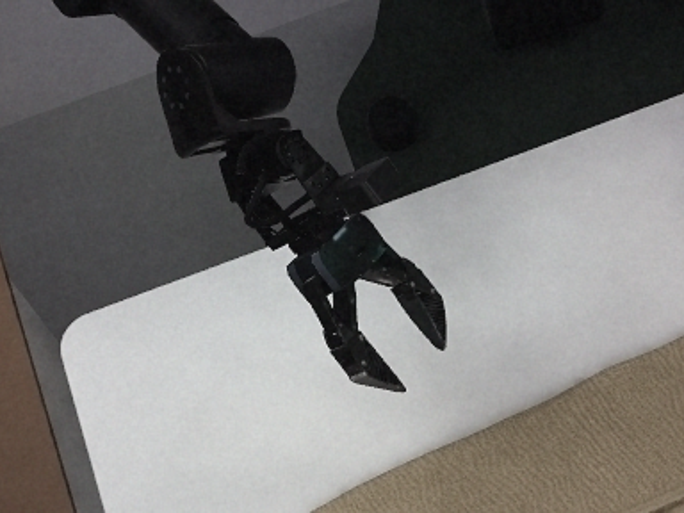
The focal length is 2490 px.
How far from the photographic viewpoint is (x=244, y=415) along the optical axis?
2.595 m

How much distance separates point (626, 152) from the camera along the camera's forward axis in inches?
103.80

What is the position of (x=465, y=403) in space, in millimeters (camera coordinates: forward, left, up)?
(2553, -127, -151)

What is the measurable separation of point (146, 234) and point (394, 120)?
0.562m

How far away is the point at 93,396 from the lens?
2637mm

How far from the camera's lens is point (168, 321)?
2.657 meters

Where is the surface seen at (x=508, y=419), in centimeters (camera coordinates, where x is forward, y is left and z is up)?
(252.3, -16.9, -16.5)

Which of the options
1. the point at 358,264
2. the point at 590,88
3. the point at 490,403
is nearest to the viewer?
the point at 358,264

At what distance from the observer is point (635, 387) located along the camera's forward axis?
2.513 meters

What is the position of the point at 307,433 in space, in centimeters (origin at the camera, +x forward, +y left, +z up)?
(257.3, 3.6, -18.3)

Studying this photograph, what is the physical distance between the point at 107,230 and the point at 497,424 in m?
1.216

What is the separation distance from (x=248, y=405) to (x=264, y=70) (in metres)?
0.411

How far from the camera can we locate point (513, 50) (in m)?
3.233

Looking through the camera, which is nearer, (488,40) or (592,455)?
(592,455)

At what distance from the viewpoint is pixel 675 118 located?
2642mm

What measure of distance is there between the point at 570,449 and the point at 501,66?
84.9 centimetres

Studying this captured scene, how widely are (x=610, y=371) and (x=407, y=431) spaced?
0.711 ft

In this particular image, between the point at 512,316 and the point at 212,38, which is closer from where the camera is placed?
the point at 212,38

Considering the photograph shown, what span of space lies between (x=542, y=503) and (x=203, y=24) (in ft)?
1.914

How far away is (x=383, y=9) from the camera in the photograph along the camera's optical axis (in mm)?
3295

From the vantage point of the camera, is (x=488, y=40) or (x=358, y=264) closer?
(x=358, y=264)

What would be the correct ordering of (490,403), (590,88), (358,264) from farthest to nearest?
(590,88) → (490,403) → (358,264)

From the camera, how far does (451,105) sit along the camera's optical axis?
126.64 inches
